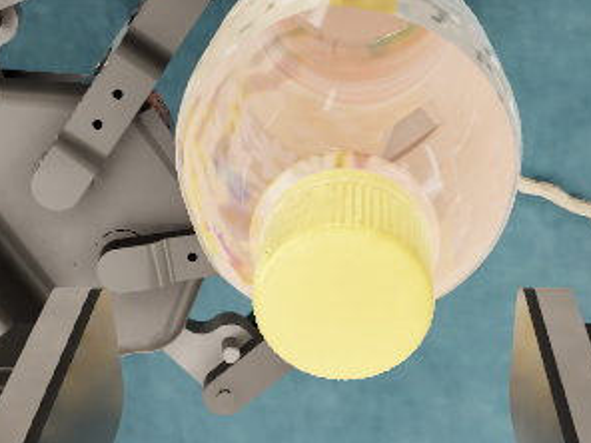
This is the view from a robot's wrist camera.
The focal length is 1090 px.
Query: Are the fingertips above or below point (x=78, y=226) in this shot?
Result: below
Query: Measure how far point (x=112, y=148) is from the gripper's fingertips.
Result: 13.9 cm
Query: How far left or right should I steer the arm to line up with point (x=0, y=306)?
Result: left 8.0 cm
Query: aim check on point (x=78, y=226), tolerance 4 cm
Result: no
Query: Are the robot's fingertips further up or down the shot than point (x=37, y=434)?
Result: up
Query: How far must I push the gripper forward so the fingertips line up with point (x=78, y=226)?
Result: 12.1 cm
